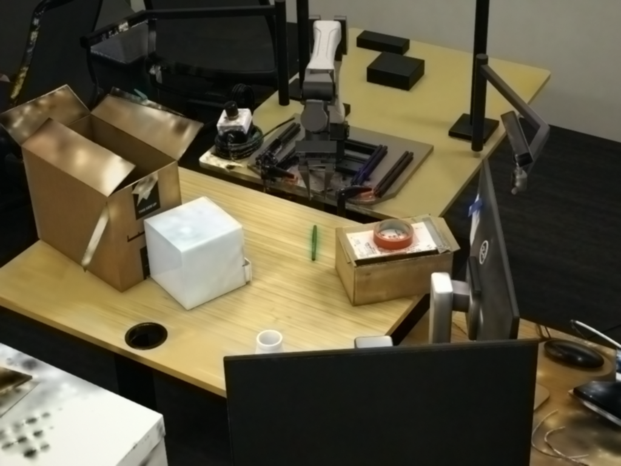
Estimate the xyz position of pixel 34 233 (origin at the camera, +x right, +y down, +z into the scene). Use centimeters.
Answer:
(-97.2, 0.1, 417.2)

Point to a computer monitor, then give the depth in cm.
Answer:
(488, 284), 214.6 cm

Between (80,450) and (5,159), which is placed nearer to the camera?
(80,450)

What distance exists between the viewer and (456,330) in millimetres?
2722

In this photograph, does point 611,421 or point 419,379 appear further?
point 611,421

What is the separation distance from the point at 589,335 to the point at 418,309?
61.8 cm

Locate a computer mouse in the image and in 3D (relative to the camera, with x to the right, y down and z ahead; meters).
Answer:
(593, 357), at (0.619, 0.273, 2.592)

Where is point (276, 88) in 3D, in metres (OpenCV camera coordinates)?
(-0.127, -0.533, 4.384)

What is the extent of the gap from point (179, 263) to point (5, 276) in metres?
0.466

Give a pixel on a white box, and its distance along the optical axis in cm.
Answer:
(187, 250), 257.5 cm

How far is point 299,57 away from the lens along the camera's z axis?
348.2cm

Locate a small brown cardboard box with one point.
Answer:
(355,250)

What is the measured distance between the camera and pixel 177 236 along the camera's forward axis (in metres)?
2.613

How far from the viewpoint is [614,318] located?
3905 millimetres

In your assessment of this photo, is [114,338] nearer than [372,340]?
No

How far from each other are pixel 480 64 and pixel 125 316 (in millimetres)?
1138

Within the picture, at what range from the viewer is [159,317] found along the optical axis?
264.1cm

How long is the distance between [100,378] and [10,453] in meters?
1.652

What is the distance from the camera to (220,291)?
8.832 feet

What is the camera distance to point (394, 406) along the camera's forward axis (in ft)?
6.642

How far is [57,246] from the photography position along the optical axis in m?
2.850

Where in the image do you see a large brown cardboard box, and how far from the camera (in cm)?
(105, 202), 258.9 cm
